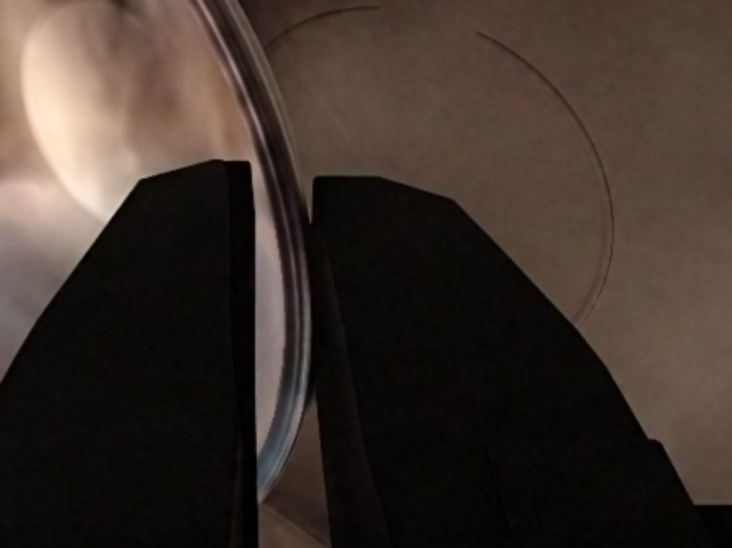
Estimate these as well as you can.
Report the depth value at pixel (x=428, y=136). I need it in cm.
12.1 centimetres.
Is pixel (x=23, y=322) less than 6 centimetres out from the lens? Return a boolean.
False
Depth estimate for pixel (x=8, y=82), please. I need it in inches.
5.1 inches.
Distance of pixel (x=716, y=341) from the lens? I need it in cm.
12.0 centimetres.
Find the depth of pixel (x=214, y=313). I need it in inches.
2.4 inches.
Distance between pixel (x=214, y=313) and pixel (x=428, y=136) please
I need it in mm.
66 millimetres.
